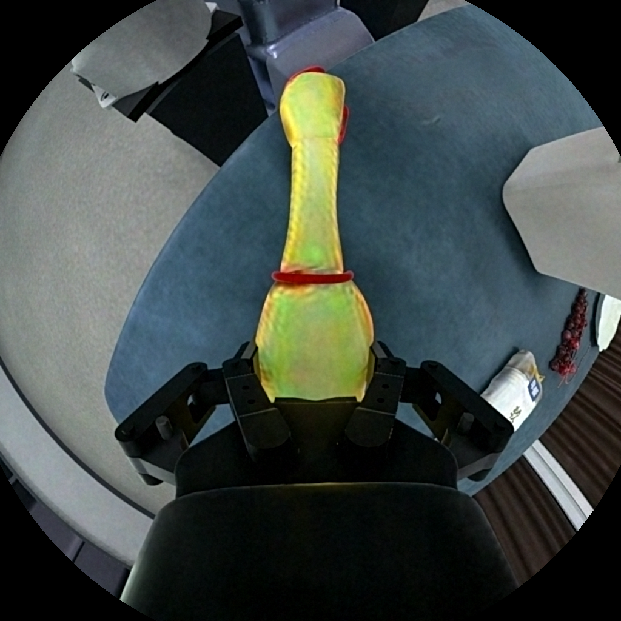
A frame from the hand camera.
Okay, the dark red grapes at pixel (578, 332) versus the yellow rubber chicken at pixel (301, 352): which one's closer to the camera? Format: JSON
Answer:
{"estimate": "yellow rubber chicken"}
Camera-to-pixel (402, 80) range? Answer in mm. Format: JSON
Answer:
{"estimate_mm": 147}
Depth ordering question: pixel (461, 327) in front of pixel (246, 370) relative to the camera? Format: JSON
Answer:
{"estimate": false}
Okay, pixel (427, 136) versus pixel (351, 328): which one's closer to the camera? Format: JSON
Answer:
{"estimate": "pixel (351, 328)"}
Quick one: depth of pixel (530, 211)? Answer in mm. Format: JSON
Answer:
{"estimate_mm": 147}
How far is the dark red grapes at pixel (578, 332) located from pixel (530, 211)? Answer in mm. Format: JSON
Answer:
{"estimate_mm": 240}
